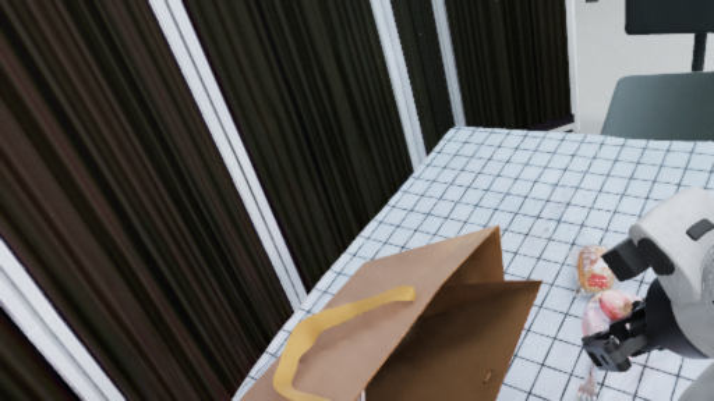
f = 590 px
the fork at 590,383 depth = 29.3 inches
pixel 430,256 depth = 27.9 inches
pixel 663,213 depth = 16.9 inches
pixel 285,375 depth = 26.1 inches
